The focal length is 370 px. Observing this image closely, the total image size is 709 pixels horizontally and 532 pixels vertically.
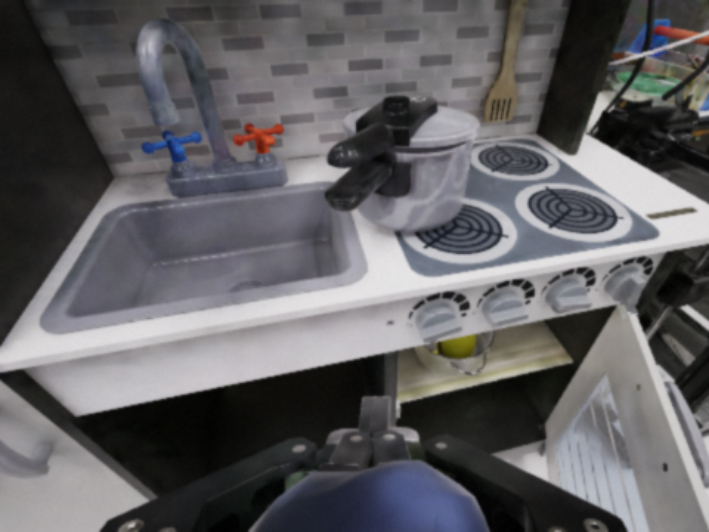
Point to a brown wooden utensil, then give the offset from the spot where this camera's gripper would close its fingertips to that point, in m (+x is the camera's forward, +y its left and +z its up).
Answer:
(505, 96), offset (0.310, -0.197, 0.303)

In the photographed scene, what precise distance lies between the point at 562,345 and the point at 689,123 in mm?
403

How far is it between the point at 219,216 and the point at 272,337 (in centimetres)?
18.2

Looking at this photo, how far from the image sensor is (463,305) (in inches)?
13.76

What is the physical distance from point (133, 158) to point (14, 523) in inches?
17.04

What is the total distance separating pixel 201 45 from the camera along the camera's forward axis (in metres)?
0.412

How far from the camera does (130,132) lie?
18.02 inches

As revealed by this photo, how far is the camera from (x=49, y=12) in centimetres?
38.0

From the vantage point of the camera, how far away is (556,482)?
538 mm

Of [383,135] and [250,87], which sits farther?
[250,87]

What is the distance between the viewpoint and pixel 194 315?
0.976 ft

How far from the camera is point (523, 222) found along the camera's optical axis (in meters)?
0.365

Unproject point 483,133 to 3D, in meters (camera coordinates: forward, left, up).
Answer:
(0.527, -0.193, 0.196)

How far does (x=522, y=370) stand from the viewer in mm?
529

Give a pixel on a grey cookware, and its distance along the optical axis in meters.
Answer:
[440, 121], 0.316 meters

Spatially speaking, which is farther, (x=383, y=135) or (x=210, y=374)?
(x=210, y=374)

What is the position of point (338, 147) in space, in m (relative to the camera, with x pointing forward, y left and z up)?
(0.258, 0.010, 0.083)

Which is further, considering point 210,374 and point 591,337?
point 591,337

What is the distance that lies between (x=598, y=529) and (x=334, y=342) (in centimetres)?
28.0
